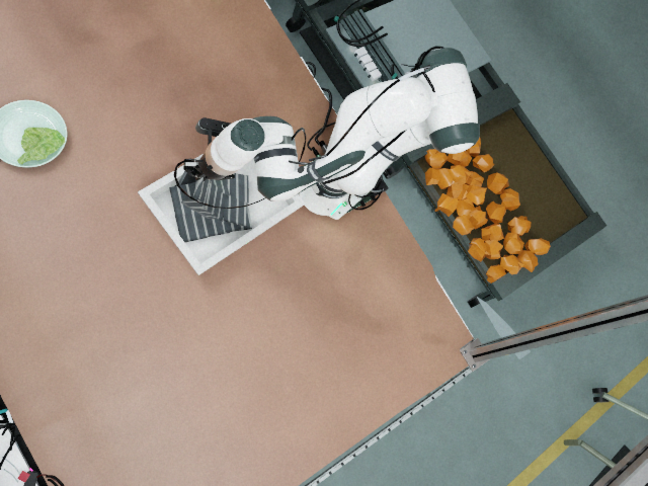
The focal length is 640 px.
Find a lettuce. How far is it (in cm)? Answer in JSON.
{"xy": [34, 137], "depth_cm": 175.5}
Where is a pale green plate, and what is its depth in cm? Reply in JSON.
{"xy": [38, 113], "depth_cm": 178.2}
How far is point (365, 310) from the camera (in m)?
1.87
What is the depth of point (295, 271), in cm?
185.2
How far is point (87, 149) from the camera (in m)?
1.80
